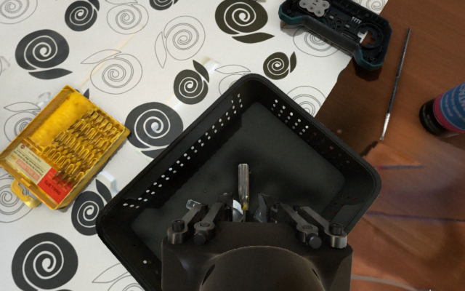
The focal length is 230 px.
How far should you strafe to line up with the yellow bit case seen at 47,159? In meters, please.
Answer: Left: 0.250 meters.
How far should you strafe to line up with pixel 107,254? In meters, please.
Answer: Left: 0.163 meters.
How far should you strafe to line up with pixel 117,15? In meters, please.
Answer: Left: 0.188 meters.
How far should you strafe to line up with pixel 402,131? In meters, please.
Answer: Right: 0.210 meters.
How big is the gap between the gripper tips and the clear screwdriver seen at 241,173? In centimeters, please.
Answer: 5.3 centimeters.
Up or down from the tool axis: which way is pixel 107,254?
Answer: Down.
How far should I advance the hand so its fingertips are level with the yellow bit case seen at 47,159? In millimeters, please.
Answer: 66 millimeters.
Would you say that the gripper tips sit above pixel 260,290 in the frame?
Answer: Yes.
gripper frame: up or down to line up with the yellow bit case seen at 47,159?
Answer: Up.
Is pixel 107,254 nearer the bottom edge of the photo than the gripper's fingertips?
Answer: Yes.
